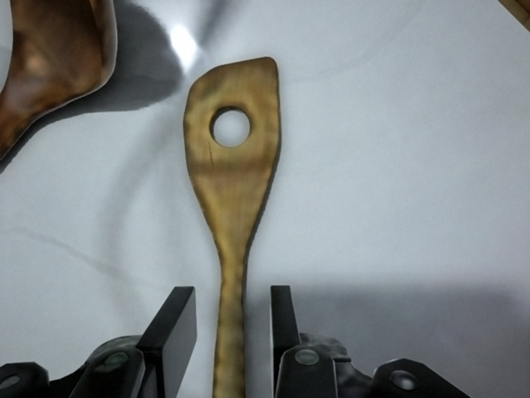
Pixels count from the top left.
<question>Do the fingers need to come up or go down in the wrist cam's view to aim at the light wooden turner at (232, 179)?</question>
<answer>To aim directly at the light wooden turner, the end effector must shift, in its own camera frame, up.</answer>
<question>Are the gripper fingertips closer than 34 cm to the surface at (415, 269)?</question>
<answer>Yes.</answer>
<question>For alignment with the surface at (448, 195), how much vertical motion in the tool frame does the gripper need?</question>
<answer>In the gripper's frame, the surface at (448, 195)'s up/down displacement from the approach line is 2.7 cm up.</answer>
<question>How far in front of the tool tip does the light wooden turner sit along the gripper's axis, ignoring sideways offset?</question>
<answer>In the gripper's forward direction, the gap from the tips to the light wooden turner measures 8.7 cm.</answer>
<question>Along the approach vector, what's the offset from the TCP to the surface at (485, 242)?</question>
<answer>The remaining forward travel before the fingers are even with the surface at (485, 242) is 8.9 cm.</answer>
<question>I'm aiming for the surface at (485, 242): left or right from here?</question>
<answer>The surface at (485, 242) lies to the gripper's right.</answer>
<question>How far do I shift left or right to line up with the light wooden turner?</question>
<answer>Lining my fingers up with the light wooden turner takes a sideways move of 0.8 cm left.</answer>
